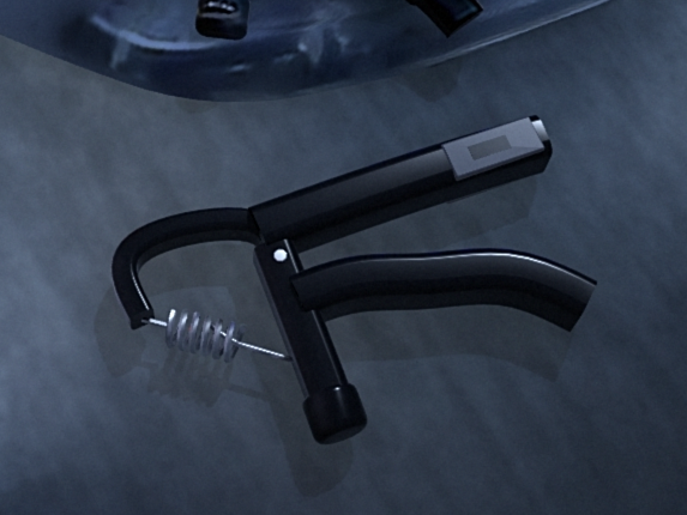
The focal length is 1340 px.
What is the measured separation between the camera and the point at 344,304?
0.422 metres

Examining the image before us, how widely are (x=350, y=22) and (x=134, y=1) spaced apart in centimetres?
7.6

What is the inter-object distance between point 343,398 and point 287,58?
125 mm

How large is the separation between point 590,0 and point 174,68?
0.507 ft

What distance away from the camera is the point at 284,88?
1.505 feet

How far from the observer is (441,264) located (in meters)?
0.424

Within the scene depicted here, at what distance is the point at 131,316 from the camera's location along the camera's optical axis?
1.354 ft

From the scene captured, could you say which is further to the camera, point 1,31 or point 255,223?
point 1,31

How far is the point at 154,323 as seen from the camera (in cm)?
41.8

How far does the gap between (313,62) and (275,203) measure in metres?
0.060

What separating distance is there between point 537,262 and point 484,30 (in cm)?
9.6

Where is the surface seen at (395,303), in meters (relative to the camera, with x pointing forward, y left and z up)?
(0.428, -0.017, -0.015)

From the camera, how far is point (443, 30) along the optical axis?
0.467 meters

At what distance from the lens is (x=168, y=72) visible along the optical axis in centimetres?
45.4

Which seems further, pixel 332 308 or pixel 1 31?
pixel 1 31

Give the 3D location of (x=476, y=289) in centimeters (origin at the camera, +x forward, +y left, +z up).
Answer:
(42.5, -4.2, -1.0)

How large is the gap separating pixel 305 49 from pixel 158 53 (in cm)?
5.0

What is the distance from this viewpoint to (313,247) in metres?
0.439

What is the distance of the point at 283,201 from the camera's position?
428 millimetres

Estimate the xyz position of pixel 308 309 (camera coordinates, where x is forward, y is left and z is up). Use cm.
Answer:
(41.5, 1.1, -1.6)

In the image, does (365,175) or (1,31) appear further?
(1,31)
